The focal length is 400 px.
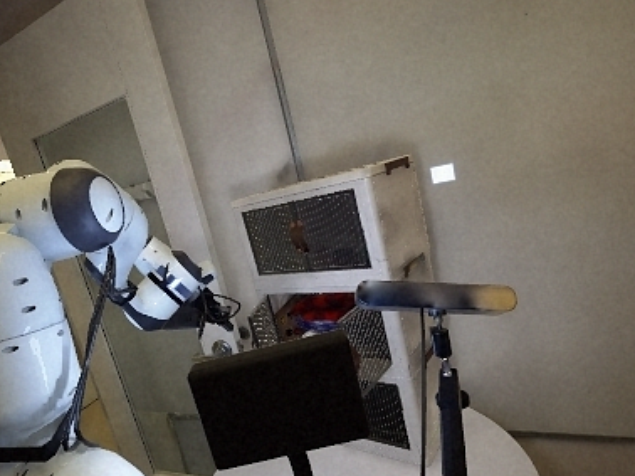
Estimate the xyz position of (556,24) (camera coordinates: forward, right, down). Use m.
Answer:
(1.139, 0.594, -0.532)

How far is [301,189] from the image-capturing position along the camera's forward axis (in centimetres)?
106.7

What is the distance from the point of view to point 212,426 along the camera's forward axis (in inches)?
11.52

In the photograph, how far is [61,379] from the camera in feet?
1.28

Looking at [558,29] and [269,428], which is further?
[558,29]

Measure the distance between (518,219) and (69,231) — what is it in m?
1.19

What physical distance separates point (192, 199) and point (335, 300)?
2.079ft

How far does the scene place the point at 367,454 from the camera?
46.48 inches

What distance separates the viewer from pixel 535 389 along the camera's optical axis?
1342mm

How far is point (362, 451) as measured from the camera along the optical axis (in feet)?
3.93

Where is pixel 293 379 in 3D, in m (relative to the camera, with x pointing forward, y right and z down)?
(0.294, -0.019, 0.107)

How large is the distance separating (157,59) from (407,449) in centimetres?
146.5

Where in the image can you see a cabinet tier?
(387, 229)

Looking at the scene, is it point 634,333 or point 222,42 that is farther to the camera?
point 222,42

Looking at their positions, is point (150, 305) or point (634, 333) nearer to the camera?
point (150, 305)

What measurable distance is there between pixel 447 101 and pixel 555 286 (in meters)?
0.63

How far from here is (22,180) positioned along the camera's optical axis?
440 mm

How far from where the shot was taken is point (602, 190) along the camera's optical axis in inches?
46.47
